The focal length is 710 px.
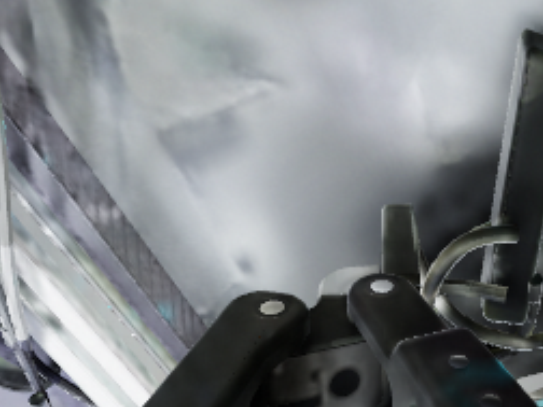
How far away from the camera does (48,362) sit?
35.6cm

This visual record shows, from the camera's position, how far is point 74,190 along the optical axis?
0.980ft

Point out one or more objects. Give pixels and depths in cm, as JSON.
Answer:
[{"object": "black bar", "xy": [539, 138], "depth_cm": 24.3}]

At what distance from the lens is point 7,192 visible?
10.17 inches

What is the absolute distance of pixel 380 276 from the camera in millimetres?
126

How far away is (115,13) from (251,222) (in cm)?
10.4

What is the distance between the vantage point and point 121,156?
30.7cm

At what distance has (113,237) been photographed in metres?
0.31

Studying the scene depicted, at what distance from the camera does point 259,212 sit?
31.3 centimetres

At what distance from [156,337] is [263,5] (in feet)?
0.52

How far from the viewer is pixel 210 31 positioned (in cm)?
26.6

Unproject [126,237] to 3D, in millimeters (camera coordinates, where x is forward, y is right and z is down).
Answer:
(320, -60, 14)

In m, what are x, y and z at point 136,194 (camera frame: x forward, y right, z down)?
(0.318, -0.056, -0.005)
